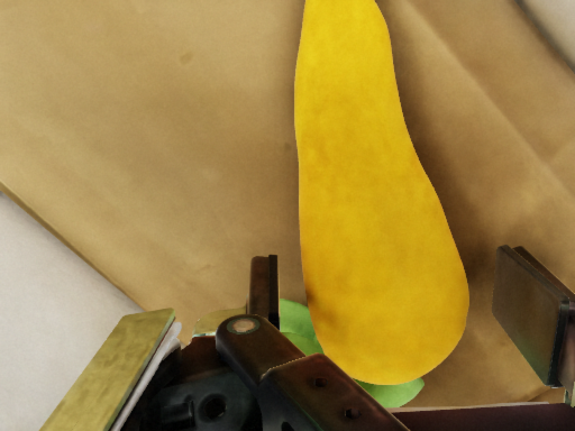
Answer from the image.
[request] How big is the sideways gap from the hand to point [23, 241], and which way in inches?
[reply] 4.3 inches left
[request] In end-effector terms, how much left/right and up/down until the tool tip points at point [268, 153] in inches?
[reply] 1.3 inches left; 1.3 inches up
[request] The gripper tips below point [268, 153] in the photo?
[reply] yes
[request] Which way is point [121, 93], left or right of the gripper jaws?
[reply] left
